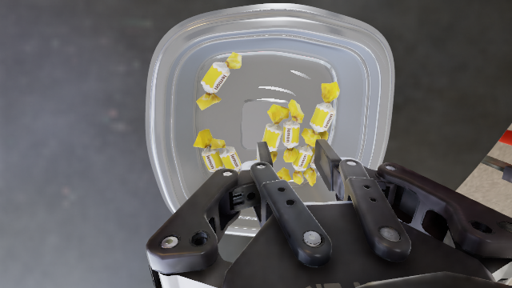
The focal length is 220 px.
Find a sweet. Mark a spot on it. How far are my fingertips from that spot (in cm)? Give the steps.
Where the fingertips would meet: at (290, 152), depth: about 17.2 cm
Sweet: at (319, 122), depth: about 19.8 cm
Ahead = object depth - fingertip depth = 19.8 - 17.2 = 2.6 cm
Right of the fingertips: about 2.9 cm
Down from the fingertips: about -2.5 cm
Straight-line distance = sqrt(ahead^2 + right^2 + down^2) = sqrt(2.6^2 + 2.9^2 + (-2.5)^2) = 4.6 cm
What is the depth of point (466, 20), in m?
0.188
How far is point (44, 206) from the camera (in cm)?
23.6
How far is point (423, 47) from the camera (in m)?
0.194
